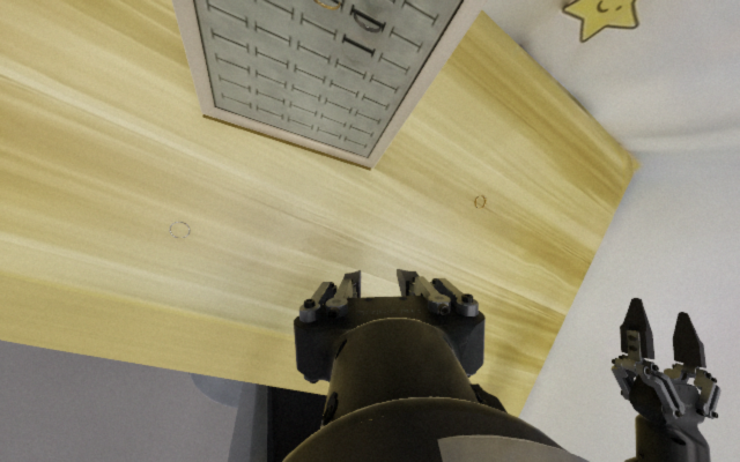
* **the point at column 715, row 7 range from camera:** 9.4 inches.
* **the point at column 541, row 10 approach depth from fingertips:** 4.6 inches.
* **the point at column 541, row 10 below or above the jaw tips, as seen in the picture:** Above.
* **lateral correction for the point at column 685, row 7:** Right.
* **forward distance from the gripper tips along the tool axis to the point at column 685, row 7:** 1.9 inches.
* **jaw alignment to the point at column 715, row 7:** Right by 13.2 inches, up by 10.2 inches.
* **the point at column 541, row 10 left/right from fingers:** Right by 8.5 inches.
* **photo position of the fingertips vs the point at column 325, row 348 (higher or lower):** Higher.
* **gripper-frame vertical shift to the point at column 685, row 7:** Up by 10.5 inches.
